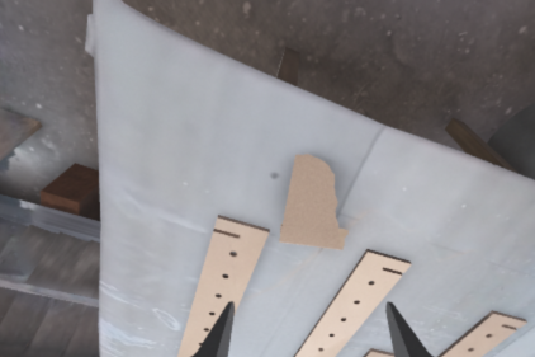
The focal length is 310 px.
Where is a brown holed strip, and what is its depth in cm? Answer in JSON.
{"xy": [464, 348], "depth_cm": 28.2}
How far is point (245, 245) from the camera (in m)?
0.210
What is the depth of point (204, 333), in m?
0.270
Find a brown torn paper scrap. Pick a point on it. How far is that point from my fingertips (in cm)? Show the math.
Where the fingertips would meet: pixel (311, 301), depth ≈ 13.8 cm
Brown torn paper scrap: pixel (318, 229), depth ≈ 17.5 cm
Ahead = object depth - fingertip depth = 17.5 - 13.8 = 3.7 cm
Right of the fingertips ≈ 0.5 cm
Down from the fingertips ≈ -2.7 cm
Total distance = sqrt(ahead^2 + right^2 + down^2) = sqrt(3.7^2 + 0.5^2 + (-2.7)^2) = 4.6 cm
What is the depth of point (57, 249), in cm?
83.6
